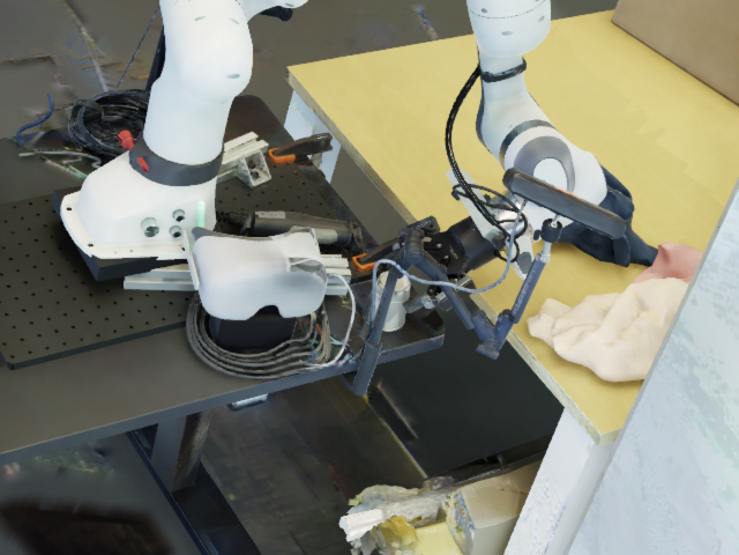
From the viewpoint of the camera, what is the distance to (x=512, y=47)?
2387mm

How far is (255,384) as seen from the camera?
247.6 cm

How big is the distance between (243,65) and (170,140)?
0.202 m

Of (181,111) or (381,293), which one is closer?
(181,111)

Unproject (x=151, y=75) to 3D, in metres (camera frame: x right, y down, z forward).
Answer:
(-0.347, -0.322, 2.848)

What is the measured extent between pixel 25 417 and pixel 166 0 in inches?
22.86

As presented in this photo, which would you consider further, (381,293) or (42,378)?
(381,293)

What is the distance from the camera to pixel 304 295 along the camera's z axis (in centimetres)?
246.7

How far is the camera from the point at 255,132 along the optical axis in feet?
9.537

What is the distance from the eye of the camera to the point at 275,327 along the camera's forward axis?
8.194 feet

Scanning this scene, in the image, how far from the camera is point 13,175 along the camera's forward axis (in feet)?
8.822

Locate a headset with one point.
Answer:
(247, 288)

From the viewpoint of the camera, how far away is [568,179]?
2.525 metres

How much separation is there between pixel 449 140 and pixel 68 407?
2.068 ft

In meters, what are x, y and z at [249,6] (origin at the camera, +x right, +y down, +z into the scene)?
(-0.160, -0.362, 2.383)

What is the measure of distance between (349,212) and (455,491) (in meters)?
0.480

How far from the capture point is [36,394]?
2367mm
